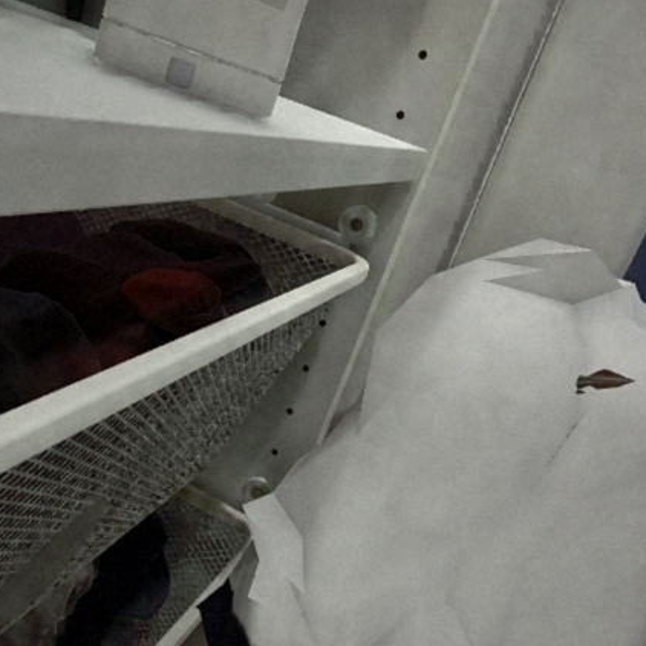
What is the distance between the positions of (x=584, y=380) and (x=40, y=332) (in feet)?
0.664

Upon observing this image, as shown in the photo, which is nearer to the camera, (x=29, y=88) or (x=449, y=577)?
(x=29, y=88)

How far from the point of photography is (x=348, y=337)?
45.9 cm

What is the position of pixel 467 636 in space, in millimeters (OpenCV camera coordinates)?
(50, 107, 252)

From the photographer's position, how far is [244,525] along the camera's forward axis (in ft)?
1.573

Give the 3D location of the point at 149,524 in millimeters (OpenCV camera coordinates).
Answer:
(-112, 130, 467)

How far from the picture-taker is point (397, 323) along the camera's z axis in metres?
0.292

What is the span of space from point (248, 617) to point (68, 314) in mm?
124

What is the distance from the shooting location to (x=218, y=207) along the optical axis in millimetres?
445

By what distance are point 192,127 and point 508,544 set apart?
0.187 meters

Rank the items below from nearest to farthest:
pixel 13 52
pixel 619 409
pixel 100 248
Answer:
pixel 13 52
pixel 619 409
pixel 100 248

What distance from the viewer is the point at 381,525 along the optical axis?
0.252 meters

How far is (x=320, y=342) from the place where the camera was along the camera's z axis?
0.465 metres

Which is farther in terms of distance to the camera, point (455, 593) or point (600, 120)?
point (600, 120)

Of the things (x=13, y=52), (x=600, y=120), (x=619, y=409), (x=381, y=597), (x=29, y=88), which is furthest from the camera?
(x=600, y=120)

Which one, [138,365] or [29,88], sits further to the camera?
[138,365]

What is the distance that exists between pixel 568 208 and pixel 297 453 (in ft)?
0.715

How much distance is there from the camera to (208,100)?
223 millimetres

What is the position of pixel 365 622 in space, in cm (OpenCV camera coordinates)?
(1.4, 9.8, 23.8)

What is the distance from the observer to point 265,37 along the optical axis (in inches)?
8.62

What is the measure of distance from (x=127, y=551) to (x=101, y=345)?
0.205 m

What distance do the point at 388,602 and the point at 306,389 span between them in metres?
0.238

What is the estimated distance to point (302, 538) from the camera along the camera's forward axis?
9.78 inches
